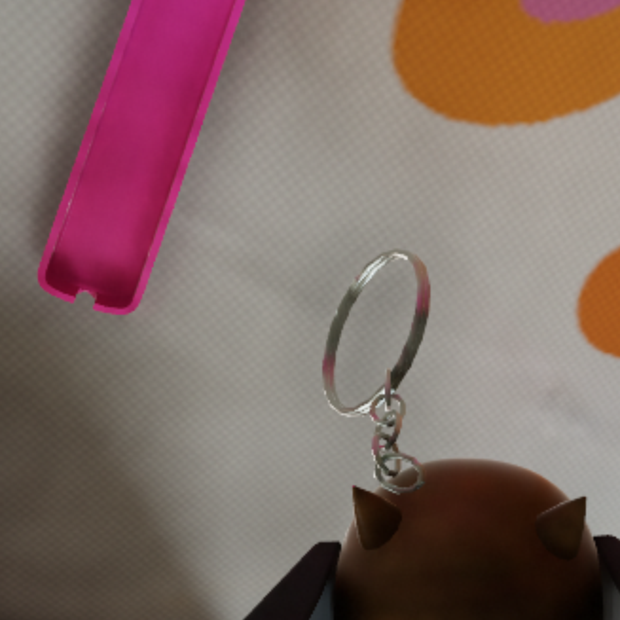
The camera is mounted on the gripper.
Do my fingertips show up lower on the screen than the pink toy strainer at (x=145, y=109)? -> Yes.
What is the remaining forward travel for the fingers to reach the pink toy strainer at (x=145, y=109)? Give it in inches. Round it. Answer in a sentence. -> The approach depth from the fingertips to the pink toy strainer at (x=145, y=109) is about 2 inches.
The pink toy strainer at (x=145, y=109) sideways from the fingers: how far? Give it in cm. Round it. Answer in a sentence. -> To be in line with the pink toy strainer at (x=145, y=109), the fingertips should slide 5 centimeters left.
